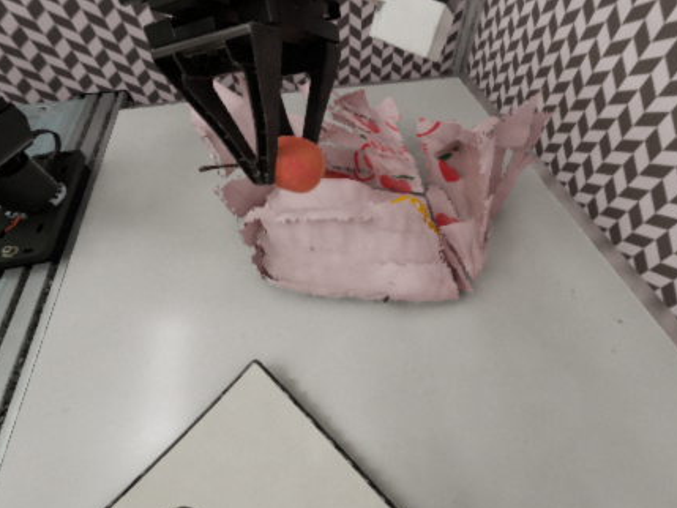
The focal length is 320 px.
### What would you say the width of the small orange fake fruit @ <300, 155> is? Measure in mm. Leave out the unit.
29

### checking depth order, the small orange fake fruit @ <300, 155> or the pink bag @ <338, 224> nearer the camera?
small orange fake fruit

